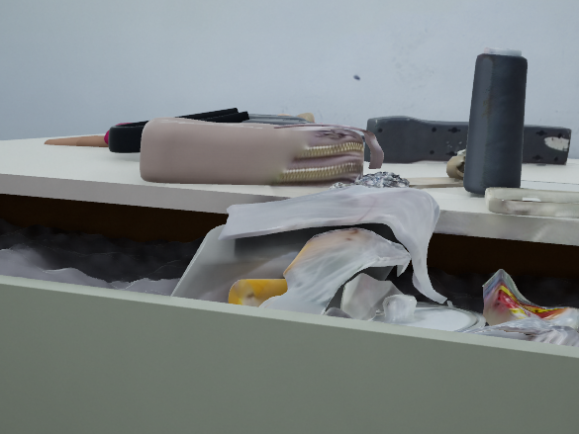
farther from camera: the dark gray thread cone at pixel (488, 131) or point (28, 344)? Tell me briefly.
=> The dark gray thread cone at pixel (488, 131) is more distant.
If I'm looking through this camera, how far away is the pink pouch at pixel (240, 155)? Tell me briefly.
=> Roughly 30.4in from the viewpoint.
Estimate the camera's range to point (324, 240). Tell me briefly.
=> Around 23.2in.
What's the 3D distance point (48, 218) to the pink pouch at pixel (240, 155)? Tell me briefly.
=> I get 13.8in.
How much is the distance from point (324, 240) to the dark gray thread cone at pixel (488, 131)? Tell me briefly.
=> They're about 8.3in apart.
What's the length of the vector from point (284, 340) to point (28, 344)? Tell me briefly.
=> Straight line: 5.3in.
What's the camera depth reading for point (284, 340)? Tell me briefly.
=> Close to 16.7in.
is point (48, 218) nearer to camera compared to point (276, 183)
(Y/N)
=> N
